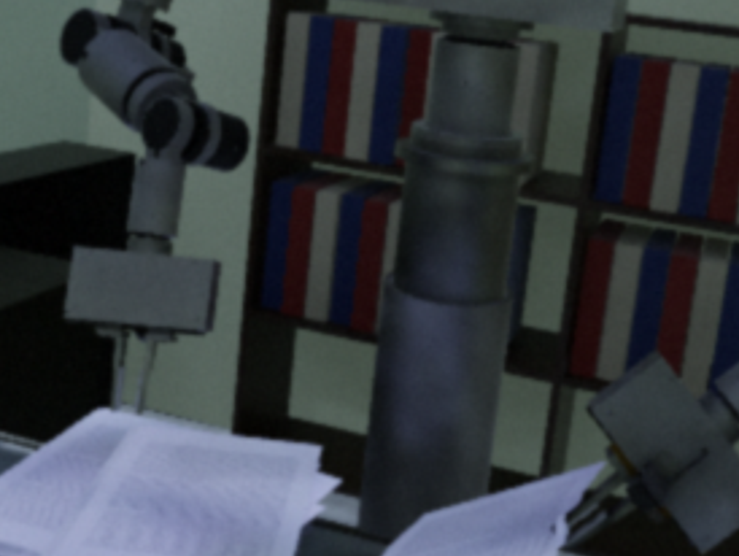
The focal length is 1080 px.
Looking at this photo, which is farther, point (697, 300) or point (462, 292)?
point (697, 300)

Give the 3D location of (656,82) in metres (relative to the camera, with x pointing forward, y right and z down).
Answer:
(2.199, 0.602, -0.409)

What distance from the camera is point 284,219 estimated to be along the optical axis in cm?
257.9

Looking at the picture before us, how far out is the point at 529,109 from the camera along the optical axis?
90.89 inches

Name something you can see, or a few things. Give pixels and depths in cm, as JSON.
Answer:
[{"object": "white printed sheet", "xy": [200, 530], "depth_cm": 107.4}]

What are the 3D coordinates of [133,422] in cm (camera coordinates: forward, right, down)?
(129.7, -27.2, 16.4)

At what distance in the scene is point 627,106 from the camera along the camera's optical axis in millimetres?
2230

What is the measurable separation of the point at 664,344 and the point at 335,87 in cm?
92.8

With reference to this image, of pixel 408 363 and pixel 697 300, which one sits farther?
pixel 697 300

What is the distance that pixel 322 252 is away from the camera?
8.361 feet

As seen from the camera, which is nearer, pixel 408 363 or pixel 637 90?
pixel 408 363

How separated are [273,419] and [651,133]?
1.28 metres

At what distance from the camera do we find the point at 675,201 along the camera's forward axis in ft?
7.33

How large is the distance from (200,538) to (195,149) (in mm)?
397

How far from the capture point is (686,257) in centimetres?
225.6

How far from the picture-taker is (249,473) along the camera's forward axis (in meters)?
1.19

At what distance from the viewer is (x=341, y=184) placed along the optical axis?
2.61 metres

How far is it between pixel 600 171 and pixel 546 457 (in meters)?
0.66
